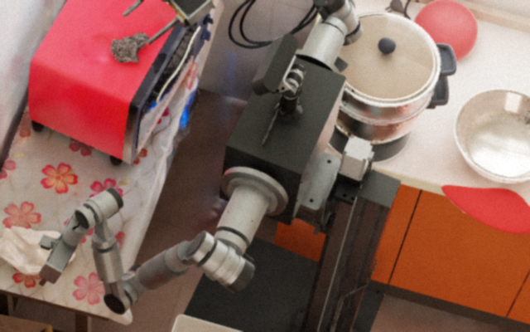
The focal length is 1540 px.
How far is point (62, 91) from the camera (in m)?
3.87
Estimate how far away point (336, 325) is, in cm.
407.2
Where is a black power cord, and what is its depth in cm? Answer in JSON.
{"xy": [248, 8], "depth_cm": 436.8}
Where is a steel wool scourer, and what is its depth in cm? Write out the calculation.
Location: (131, 48)
Endpoints: (112, 53), (144, 45)
Size in the image = sqrt((144 - 112)**2 + (53 - 45)**2) = 33 px
True size ~ 8.3 cm
Distance = focal length * true size / size in the image = 1540 * 8.3 / 33 = 387.3 cm
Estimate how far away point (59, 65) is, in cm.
383.0
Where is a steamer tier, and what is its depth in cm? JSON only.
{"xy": [445, 68], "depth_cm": 394.7}
